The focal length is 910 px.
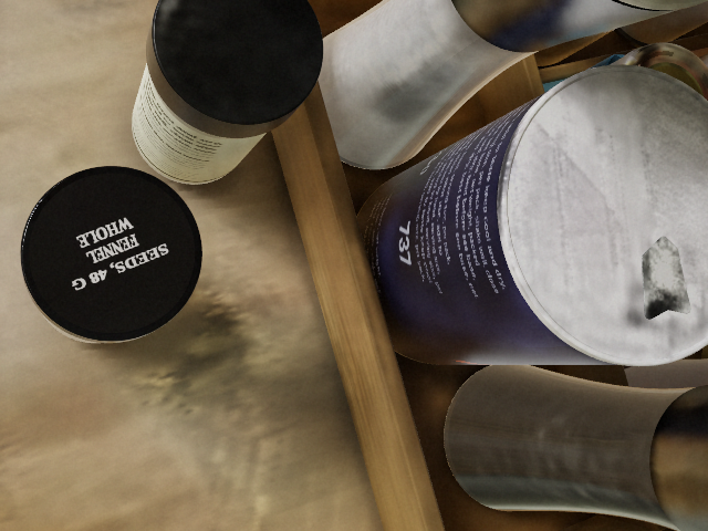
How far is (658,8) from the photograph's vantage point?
20.0cm

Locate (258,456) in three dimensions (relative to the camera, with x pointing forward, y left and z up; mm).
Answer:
(361, 38, -76)

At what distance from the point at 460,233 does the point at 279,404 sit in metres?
0.135

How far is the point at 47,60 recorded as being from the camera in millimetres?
352

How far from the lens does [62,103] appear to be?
1.155ft

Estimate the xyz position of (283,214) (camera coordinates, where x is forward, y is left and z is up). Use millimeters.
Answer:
(375, 29, 21)

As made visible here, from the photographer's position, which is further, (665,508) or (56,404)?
(56,404)

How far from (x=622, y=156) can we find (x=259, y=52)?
108 mm

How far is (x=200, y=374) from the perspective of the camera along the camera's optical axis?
358mm

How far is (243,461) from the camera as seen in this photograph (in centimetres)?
35.9

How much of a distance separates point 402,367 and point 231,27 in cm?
16.7

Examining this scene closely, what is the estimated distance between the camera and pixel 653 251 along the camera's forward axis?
253 mm

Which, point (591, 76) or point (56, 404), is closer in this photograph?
point (591, 76)

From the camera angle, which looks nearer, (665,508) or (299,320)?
(665,508)

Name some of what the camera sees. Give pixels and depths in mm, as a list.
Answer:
- pepper grinder (497,433): 341 mm

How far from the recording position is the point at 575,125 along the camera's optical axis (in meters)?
0.249

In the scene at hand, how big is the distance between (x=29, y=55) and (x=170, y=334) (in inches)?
4.75

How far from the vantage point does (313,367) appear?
37.2 cm
